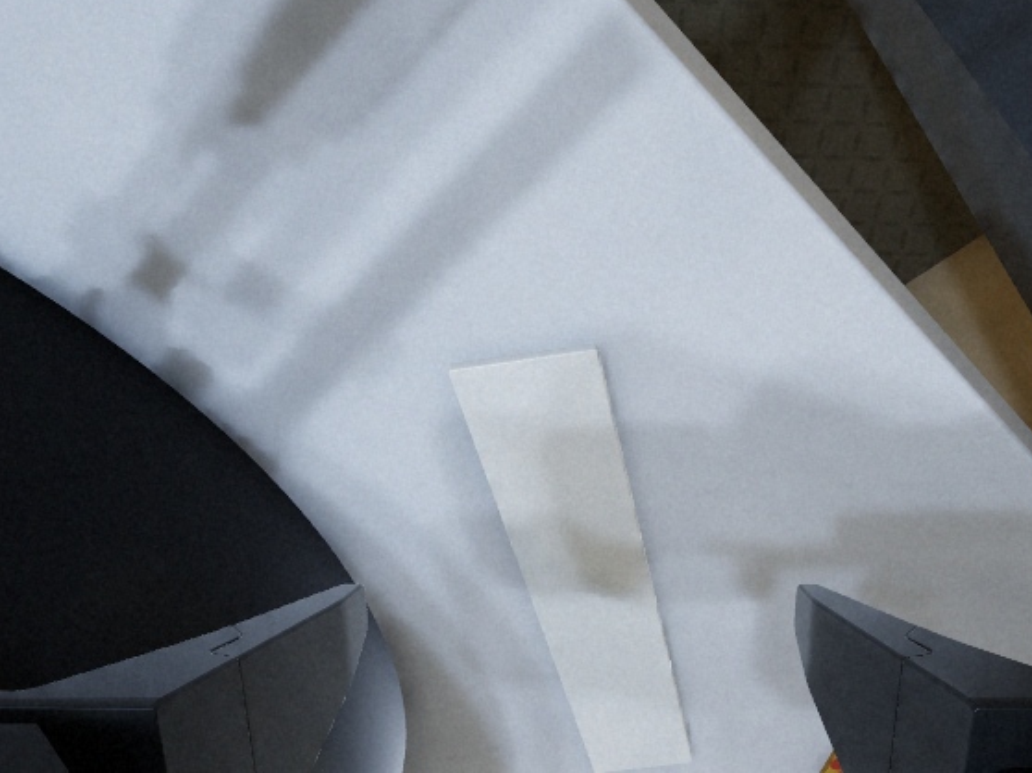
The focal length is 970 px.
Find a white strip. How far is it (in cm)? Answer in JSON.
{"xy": [561, 444], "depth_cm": 26.2}
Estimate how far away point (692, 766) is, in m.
0.383
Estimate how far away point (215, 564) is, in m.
0.239
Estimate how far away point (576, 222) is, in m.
0.221
